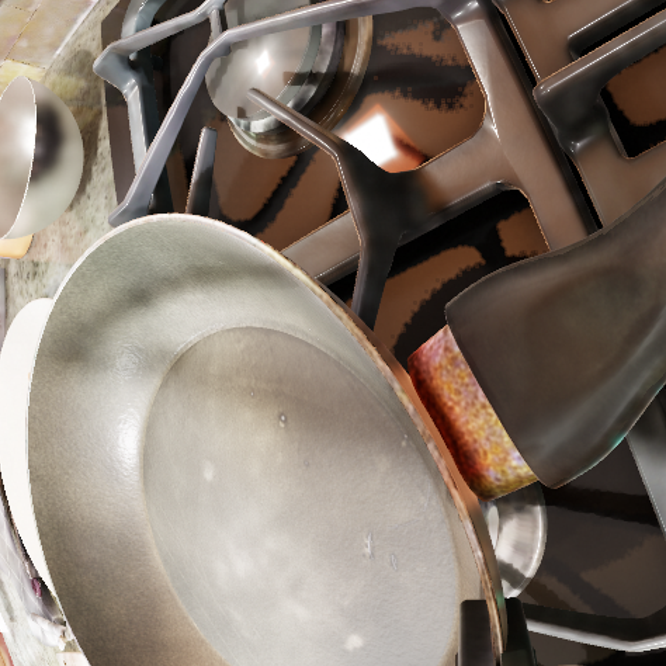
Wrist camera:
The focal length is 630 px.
<question>So is the grate @ (455, 184) further from the camera than 0.1 metres, would you say? Reply YES or NO.</question>
<answer>YES</answer>
<question>Tell me whether the bowl @ (24, 135) is closer to the camera than the spot at (457, 40). Reply YES or NO.</question>
<answer>NO</answer>
<question>Which of the two, the spot at (3, 580) or the spot at (662, 49), is further from the camera?</question>
<answer>spot at (3, 580)</answer>
<question>I'm trying to tell which is farther from the camera, the frying pan @ (336, 557) or the spot at (97, 129).</question>
<answer>spot at (97, 129)</answer>
<question>Measure how far the frying pan @ (336, 557) and the bowl @ (24, 135) are from each other. Report lengths in meters. Leave out the unit.</question>
<answer>0.446</answer>
<question>Judging from the image, how far is the spot at (291, 458) from the grate @ (455, 184)? Report lengths in meters. Leave out the unit.</question>
<answer>0.109</answer>
<question>Please tell me the depth of the spot at (291, 458) as seen from the camera. Report lengths in meters. Leave out the unit.</question>
<answer>0.194</answer>
<question>How far back from the lens is the spot at (48, 543)? Report lengths in meters. Leave out the unit.</question>
<answer>0.239</answer>
